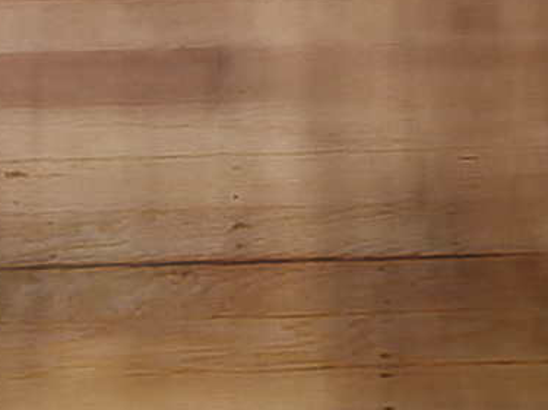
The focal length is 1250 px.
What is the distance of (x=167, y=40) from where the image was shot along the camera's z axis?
3.992ft

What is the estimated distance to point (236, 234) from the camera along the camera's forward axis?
3.999ft

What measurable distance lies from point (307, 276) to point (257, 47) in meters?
0.229

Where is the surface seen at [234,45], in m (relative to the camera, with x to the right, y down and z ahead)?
(-0.039, -0.156, 1.224)

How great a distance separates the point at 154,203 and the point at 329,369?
236 mm

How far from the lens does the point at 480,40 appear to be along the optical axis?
4.111ft

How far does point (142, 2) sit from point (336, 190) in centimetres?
26.4

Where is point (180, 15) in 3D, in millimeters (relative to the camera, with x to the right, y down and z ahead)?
(-91, -186, 1219)

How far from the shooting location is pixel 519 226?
1.252 meters

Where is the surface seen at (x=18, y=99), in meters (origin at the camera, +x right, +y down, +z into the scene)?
(-0.248, -0.102, 1.198)

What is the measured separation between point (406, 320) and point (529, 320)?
0.121 metres

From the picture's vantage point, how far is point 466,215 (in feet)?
4.089

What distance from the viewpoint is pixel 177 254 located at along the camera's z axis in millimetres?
1212

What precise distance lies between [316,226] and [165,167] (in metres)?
0.158

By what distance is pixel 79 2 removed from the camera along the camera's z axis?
1208 millimetres

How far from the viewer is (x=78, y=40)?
1207 millimetres

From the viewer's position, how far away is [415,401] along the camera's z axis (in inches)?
48.60

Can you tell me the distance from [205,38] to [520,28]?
1.022 ft
